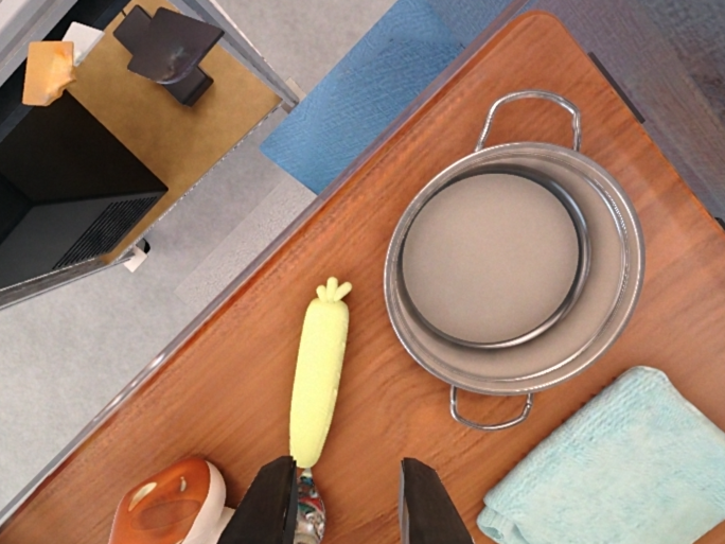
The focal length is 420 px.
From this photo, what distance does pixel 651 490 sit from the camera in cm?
21.0

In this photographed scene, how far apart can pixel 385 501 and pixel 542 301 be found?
0.432 feet

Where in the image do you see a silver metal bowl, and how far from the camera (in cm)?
[490,314], 19.6 cm

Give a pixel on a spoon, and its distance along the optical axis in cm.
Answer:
[313,433], 19.7 cm

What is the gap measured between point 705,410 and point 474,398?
11.5 cm

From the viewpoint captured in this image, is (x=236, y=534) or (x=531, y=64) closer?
(x=236, y=534)

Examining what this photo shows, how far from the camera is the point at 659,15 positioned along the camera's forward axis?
210 millimetres

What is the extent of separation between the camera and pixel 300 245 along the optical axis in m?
0.190

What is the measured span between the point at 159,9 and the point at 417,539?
243 mm

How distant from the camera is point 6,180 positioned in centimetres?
39.7

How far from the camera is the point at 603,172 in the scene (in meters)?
0.150

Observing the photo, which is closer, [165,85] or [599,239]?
[599,239]

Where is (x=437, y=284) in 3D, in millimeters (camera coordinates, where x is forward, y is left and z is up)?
(193, -34, -6)

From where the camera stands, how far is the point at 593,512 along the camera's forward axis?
0.699 ft

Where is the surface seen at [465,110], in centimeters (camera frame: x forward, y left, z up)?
(17.5, -4.4, 6.8)

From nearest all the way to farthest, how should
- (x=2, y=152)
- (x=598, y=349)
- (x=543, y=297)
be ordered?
(x=598, y=349), (x=543, y=297), (x=2, y=152)

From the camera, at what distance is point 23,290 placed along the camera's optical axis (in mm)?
563

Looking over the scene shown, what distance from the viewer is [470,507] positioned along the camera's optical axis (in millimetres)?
224

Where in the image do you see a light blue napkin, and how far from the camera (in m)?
[609,497], 0.211 m

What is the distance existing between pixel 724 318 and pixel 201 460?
0.850ft
